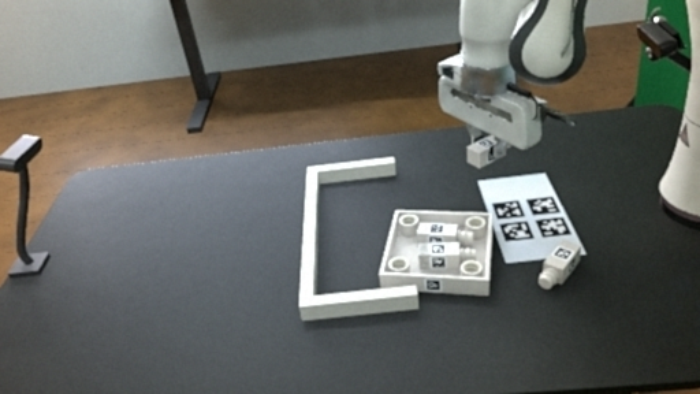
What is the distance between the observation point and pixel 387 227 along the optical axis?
1.110 m

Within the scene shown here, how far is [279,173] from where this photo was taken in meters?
1.300

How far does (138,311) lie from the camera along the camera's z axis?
1.013 metres

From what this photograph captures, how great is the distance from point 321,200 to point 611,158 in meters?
0.550

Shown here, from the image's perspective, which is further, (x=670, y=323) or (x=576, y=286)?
(x=576, y=286)

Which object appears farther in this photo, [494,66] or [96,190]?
[96,190]

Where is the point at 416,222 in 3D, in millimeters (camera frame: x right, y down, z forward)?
(110, 42, 1061)

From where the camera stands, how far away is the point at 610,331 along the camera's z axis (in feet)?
2.838

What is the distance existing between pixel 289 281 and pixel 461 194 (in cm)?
35.7

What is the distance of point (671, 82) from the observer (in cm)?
210.9

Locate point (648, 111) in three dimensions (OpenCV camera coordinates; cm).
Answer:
(61.8, -17.7, 132.2)

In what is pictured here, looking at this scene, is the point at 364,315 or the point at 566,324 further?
the point at 364,315

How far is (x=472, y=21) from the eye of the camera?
0.930 meters

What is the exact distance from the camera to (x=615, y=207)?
1080 mm

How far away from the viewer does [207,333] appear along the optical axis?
3.134 ft

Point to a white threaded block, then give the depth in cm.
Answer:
(561, 267), 93.4 cm

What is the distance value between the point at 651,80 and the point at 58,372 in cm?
205.3

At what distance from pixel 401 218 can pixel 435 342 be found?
25.3 cm
